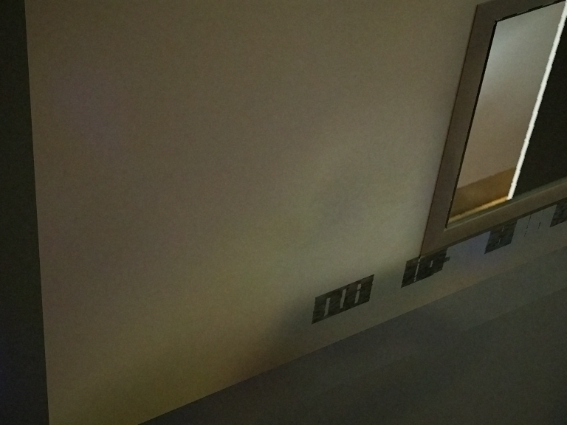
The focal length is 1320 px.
Question: Are the camera and pixel 492,161 separated by more than 4 metres? Return a boolean.
Answer: False

Question: is pixel 532,97 closer than 4.9 metres to the camera
Return a boolean.
Answer: True

Question: how far away is pixel 528,189 from pixel 532,97
(Unit: m)
Answer: About 0.28 metres.

Question: Please tell me the depth of pixel 535,99 as seen from the camera. (Unit: m)
Answer: About 2.57 metres.

Question: Given 3 metres, is pixel 514,41 nearer the camera than that? Return a boolean.
Answer: True

Question: Give me the depth of pixel 545,8. (Unit: m)
Answer: About 2.39 metres.

Question: Looking at this photo, what's the depth of pixel 545,68? (Unit: m)
Answer: About 2.52 metres.

